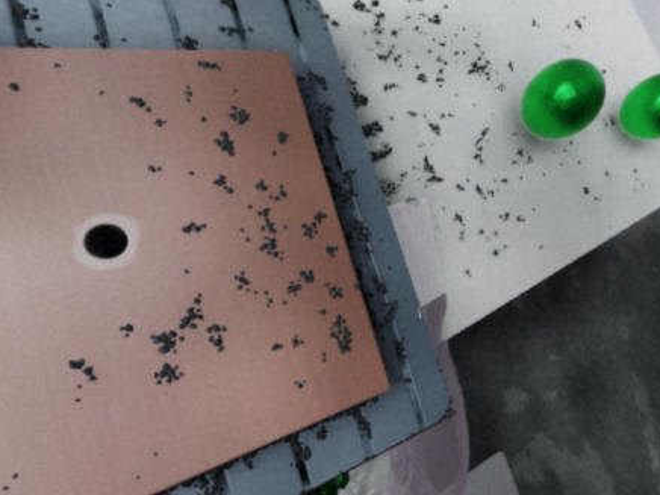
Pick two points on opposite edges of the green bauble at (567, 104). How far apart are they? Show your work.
Real size ≈ 3.6 cm
Opposite edges: (537, 74), (588, 125)
Apparent size = √((588 − 537)² + (125 − 74)²) = 72 px
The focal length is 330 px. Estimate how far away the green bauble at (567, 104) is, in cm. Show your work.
Distance = focal length × real size / apparent size = 330 × 3.6 / 72 = 16.5 cm
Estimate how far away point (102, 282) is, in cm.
7.6
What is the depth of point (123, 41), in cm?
9.8
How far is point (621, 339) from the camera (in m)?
1.142
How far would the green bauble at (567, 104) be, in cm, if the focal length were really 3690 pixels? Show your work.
Distance = focal length × real size / apparent size = 3690 × 3.6 / 72 = 184.5 cm
